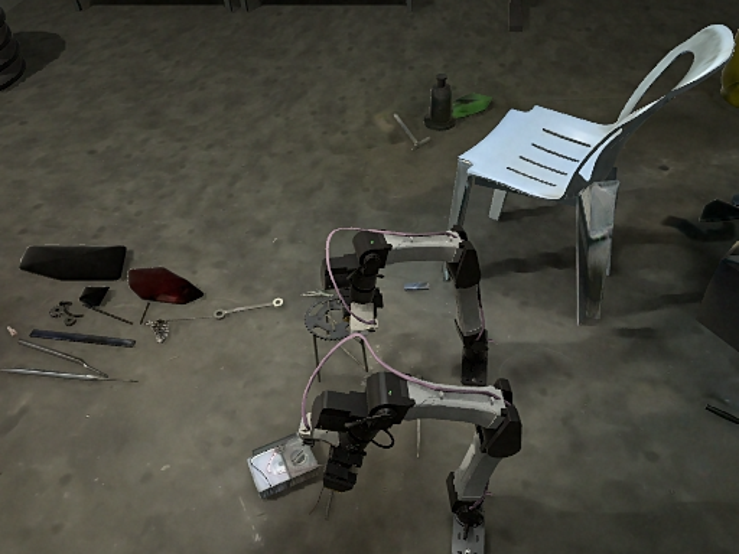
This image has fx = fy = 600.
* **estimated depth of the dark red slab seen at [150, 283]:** 1.94 meters
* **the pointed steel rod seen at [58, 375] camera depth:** 1.73 meters
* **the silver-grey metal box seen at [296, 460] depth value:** 1.46 meters
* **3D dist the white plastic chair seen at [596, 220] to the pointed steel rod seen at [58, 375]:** 1.56 meters
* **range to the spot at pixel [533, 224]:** 2.11 meters
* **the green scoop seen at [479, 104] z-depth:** 2.66 meters
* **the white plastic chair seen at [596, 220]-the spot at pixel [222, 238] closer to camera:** the white plastic chair seen at [596, 220]
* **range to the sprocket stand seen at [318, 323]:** 1.57 meters
